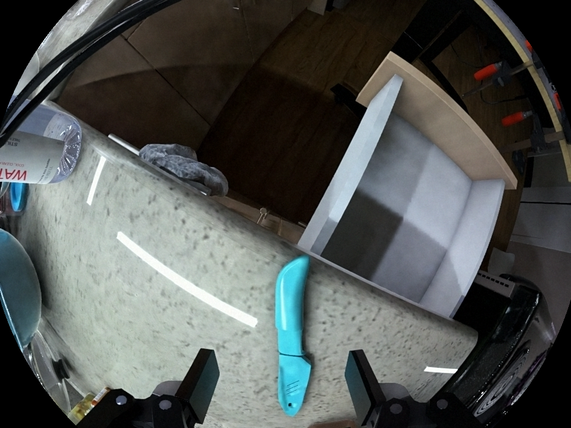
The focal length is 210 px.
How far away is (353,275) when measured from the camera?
162 mm

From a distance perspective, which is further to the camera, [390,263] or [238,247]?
[390,263]

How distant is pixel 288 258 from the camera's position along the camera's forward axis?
148 mm

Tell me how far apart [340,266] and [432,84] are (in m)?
0.281

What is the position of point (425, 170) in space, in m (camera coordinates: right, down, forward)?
(0.226, -0.071, 0.273)

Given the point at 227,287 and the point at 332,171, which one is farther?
the point at 332,171

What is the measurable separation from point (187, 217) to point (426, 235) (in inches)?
13.18

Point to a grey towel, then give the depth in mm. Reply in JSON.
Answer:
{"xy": [183, 166], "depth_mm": 213}

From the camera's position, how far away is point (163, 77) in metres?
0.425

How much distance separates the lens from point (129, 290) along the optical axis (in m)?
0.147

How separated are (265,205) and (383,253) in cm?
75.6

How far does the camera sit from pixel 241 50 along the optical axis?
2.227 feet

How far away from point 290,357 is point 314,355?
0.079 feet

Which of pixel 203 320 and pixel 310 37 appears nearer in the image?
pixel 203 320

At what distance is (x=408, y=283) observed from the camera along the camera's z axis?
285 millimetres

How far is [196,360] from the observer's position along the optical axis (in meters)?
0.074

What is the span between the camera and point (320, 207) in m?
0.261

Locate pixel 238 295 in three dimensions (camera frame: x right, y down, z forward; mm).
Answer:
(-36, 63, 148)

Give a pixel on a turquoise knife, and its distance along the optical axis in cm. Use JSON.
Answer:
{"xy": [294, 314], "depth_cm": 13.6}
